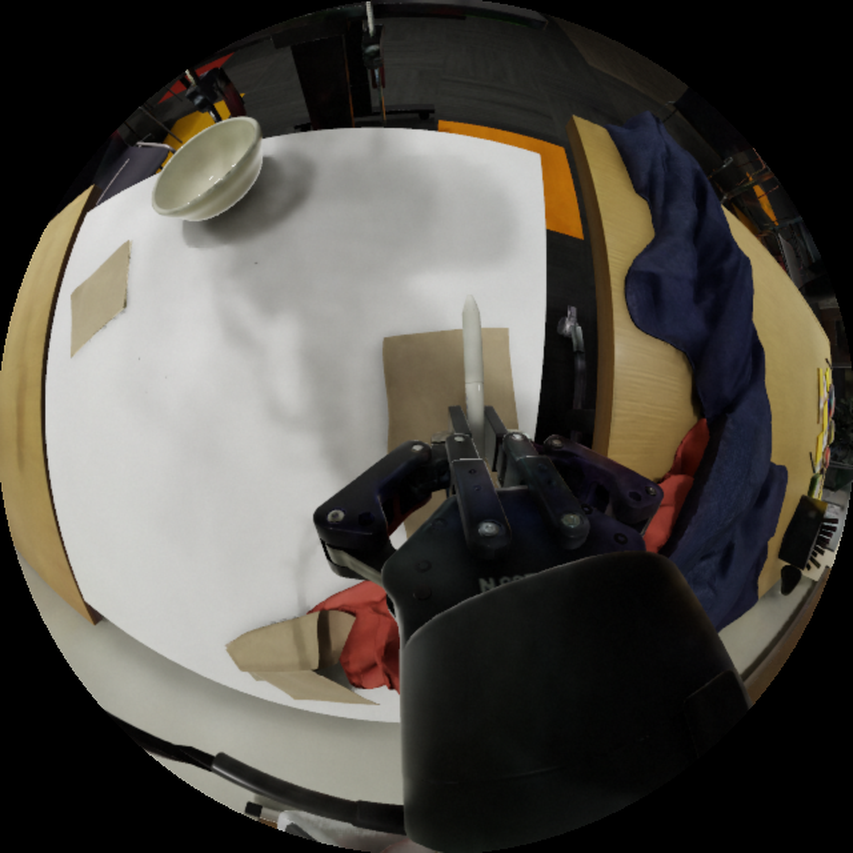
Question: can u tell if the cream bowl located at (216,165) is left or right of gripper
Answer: Easy: left.

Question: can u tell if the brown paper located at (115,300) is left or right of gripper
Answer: Easy: left.

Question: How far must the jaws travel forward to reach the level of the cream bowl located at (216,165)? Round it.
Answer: Looks like 6 inches.

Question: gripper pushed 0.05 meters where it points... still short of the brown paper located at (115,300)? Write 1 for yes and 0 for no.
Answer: 1

